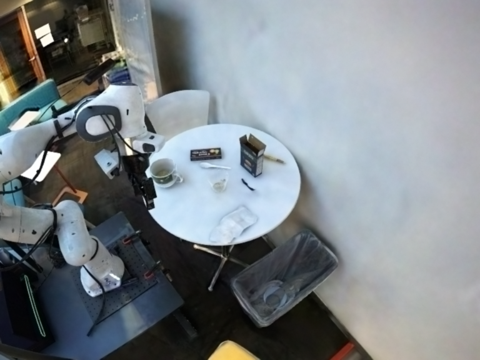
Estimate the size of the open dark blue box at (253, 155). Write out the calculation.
True size ≈ 19.7 cm
Edge pixels: (252, 134), (254, 177)
Apparent size = √((254 − 252)² + (177 − 134)²) = 43 px
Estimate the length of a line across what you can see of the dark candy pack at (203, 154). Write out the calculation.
True size ≈ 15.2 cm
Edge pixels: (190, 155), (221, 153)
Apparent size = √((221 − 190)² + (155 − 153)²) = 31 px
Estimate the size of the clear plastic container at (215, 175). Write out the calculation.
True size ≈ 9.7 cm
Edge pixels: (213, 169), (224, 188)
Apparent size = √((224 − 213)² + (188 − 169)²) = 22 px
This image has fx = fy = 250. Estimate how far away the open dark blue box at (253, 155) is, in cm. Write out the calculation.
Depth = focal length × true size / apparent size = 250 × 19.7 / 43 = 114.5 cm
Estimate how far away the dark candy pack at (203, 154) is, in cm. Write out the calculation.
Depth = focal length × true size / apparent size = 250 × 15.2 / 31 = 122.6 cm
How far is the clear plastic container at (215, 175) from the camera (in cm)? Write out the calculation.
Depth = focal length × true size / apparent size = 250 × 9.7 / 22 = 110.2 cm
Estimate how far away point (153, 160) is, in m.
1.21
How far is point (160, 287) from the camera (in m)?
0.94
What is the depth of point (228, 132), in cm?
135.6
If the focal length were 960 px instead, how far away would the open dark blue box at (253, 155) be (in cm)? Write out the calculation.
Depth = focal length × true size / apparent size = 960 × 19.7 / 43 = 439.8 cm
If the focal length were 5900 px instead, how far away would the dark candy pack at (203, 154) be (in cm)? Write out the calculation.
Depth = focal length × true size / apparent size = 5900 × 15.2 / 31 = 2892.9 cm
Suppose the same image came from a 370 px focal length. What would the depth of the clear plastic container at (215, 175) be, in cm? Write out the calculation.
Depth = focal length × true size / apparent size = 370 × 9.7 / 22 = 163.1 cm
